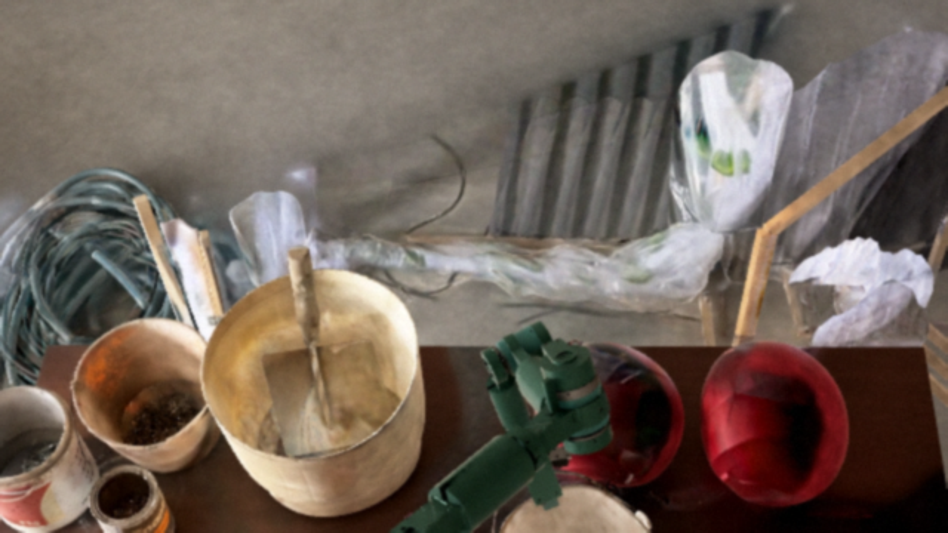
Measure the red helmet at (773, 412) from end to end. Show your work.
Real size ≈ 26.1 cm
Edges: (773, 340), (773, 505)
Size in pixels = 505 - 340 = 165 px
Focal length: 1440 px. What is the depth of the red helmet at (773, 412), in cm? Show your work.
Distance = focal length · real size / size in pixels = 1440 · 26.1 / 165 = 227.8 cm
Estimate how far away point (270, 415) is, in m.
2.524
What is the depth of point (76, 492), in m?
2.392
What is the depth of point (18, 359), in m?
3.426
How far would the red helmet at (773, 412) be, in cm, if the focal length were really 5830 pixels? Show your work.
Distance = focal length · real size / size in pixels = 5830 · 26.1 / 165 = 922.2 cm
